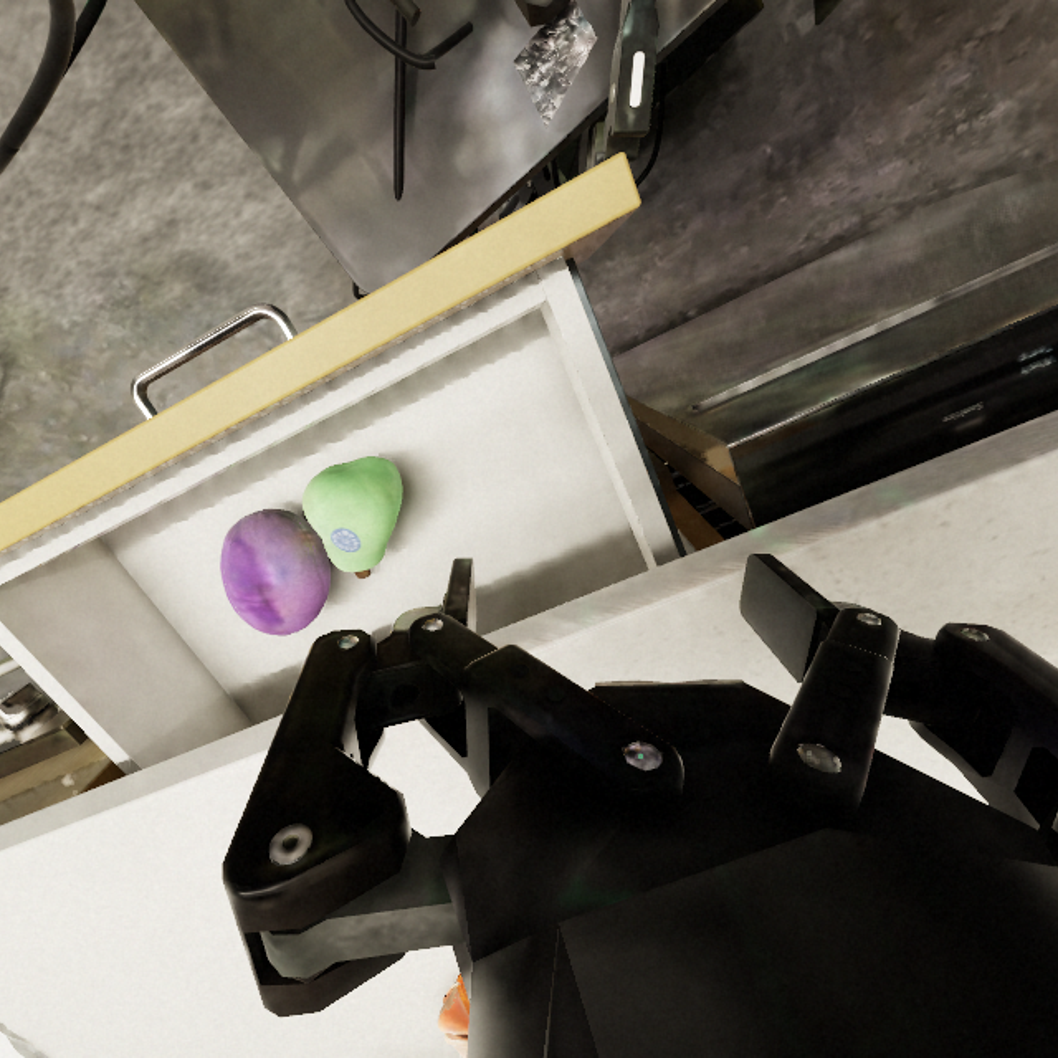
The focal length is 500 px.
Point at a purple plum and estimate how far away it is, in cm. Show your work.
Position in the image: (260, 556)
Opposite edges: (275, 509), (275, 634)
Apparent span = 634 − 509 = 125 px
True span ≈ 8.5 cm
Depth = focal length × true span ÷ apparent span = 500 × 8.5 ÷ 125 = 34.0 cm
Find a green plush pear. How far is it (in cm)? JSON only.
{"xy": [341, 506], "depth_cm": 29.9}
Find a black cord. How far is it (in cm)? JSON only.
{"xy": [61, 50], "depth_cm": 11.8}
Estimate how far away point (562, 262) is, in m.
0.222
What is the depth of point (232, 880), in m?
0.064
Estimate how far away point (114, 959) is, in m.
0.313
